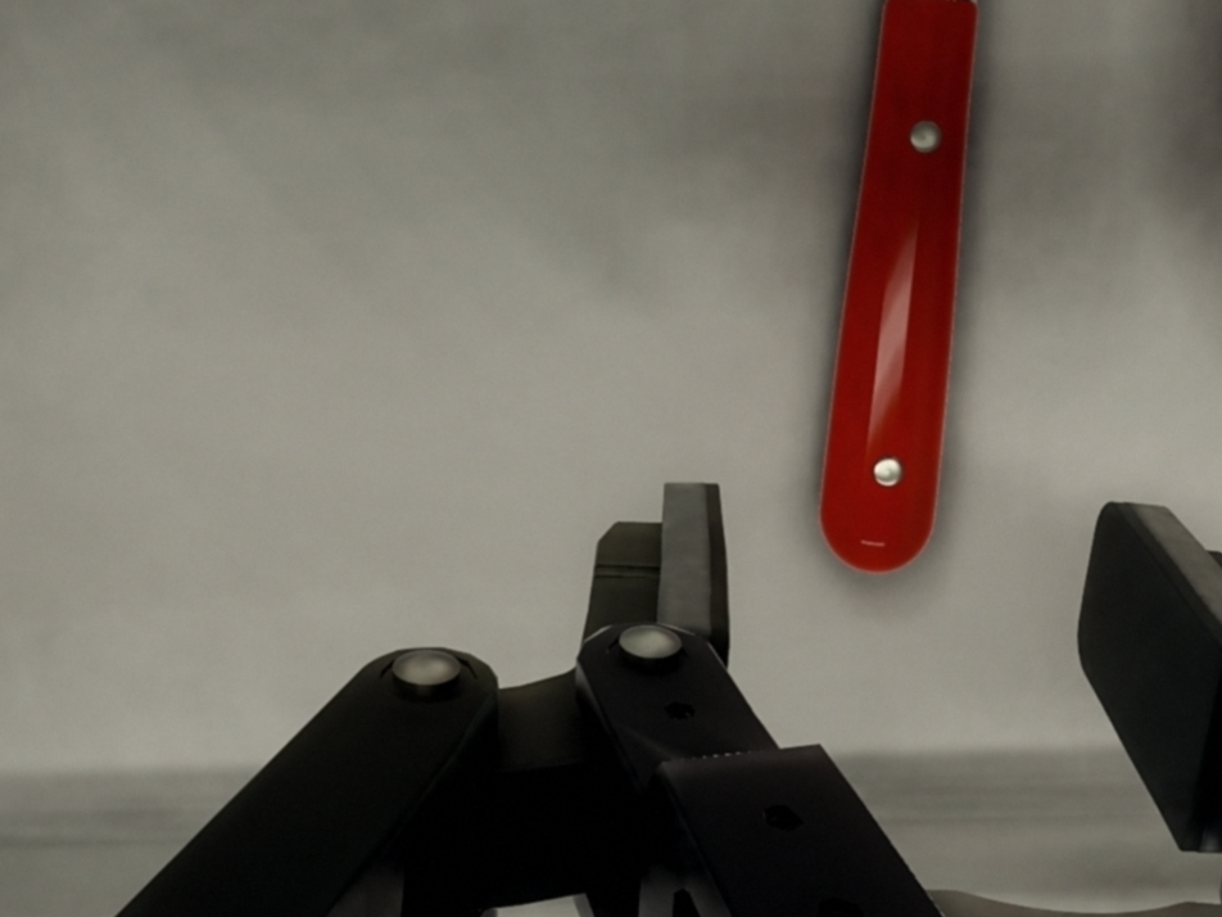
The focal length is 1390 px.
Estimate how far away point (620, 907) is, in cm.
11.8
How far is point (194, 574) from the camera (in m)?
0.228
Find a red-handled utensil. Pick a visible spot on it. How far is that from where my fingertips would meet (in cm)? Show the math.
Where the fingertips would meet: at (899, 563), depth ≈ 16.6 cm
Red-handled utensil: at (867, 433), depth ≈ 21.1 cm
Forward = object depth - fingertip depth = 21.1 - 16.6 = 4.5 cm
Right of the fingertips ≈ 0.4 cm
Down from the fingertips ≈ -1.5 cm
Total distance = √(forward² + right² + down²) = √(4.5² + 0.4² + (-1.5)²) = 4.8 cm
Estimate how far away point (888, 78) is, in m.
0.207
